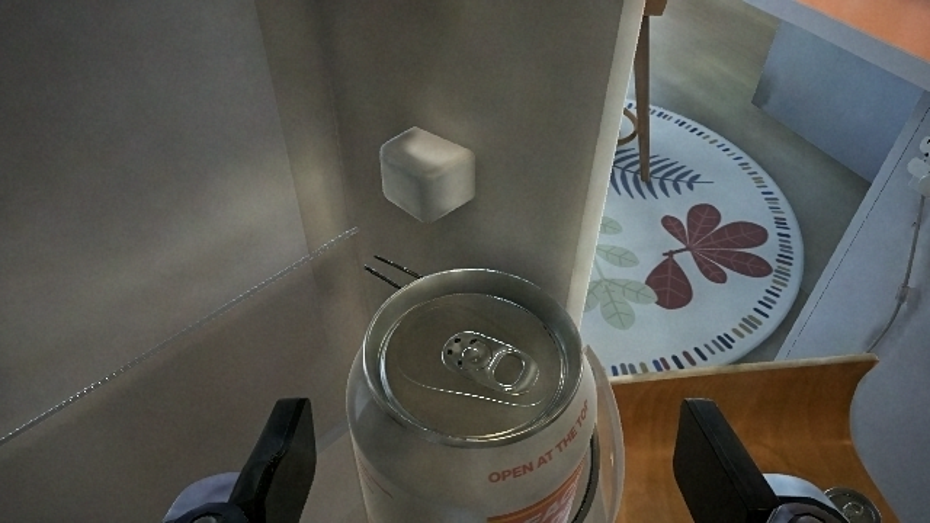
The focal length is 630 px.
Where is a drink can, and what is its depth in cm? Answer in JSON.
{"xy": [474, 365], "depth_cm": 15.5}
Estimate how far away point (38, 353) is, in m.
0.165
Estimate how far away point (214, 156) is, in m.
0.175
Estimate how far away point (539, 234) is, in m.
0.167
